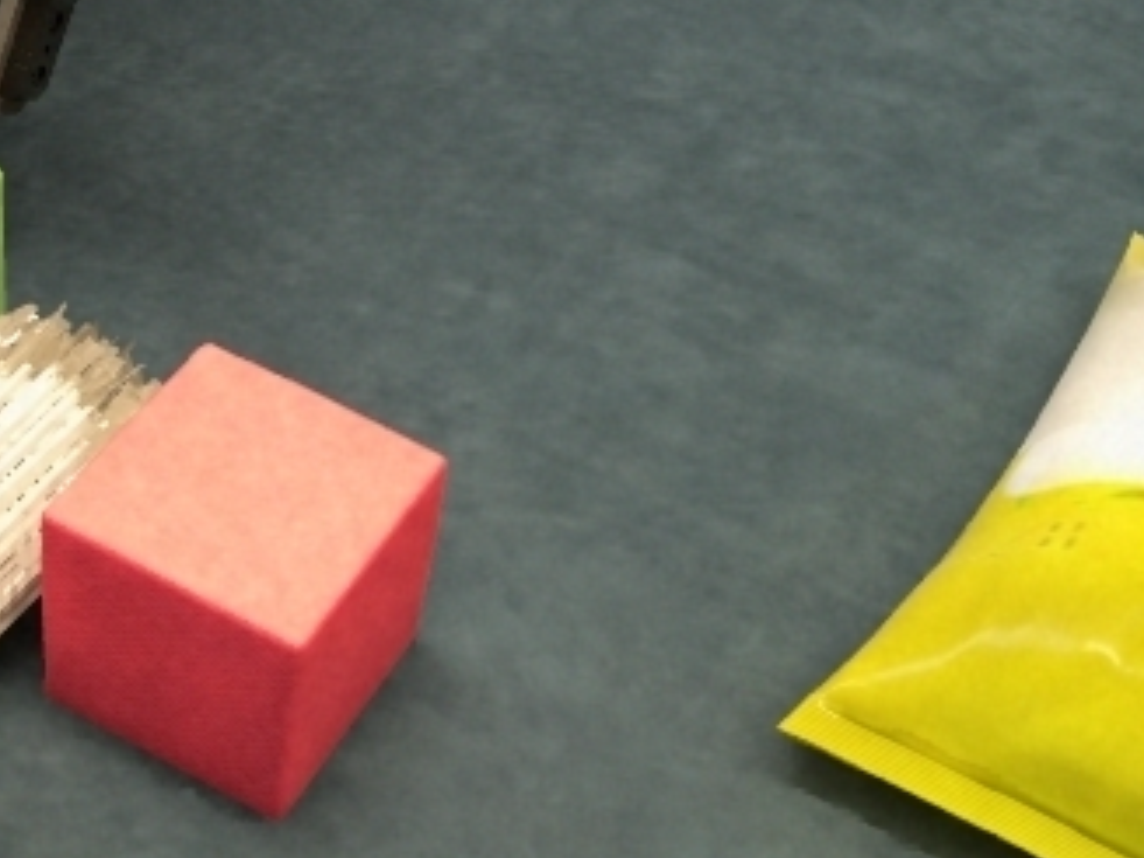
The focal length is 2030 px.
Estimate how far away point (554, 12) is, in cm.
75.2
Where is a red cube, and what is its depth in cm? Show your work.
Location: (243, 481)
Opposite edges: (136, 745), (325, 397)
Size in the image = sqrt((325 - 136)**2 + (745 - 397)**2) = 396 px
Actual size ~ 9.7 cm
Depth = focal length * actual size / size in the image = 2030 * 9.7 / 396 = 49.7 cm
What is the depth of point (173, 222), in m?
0.641
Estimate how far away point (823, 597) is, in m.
0.565
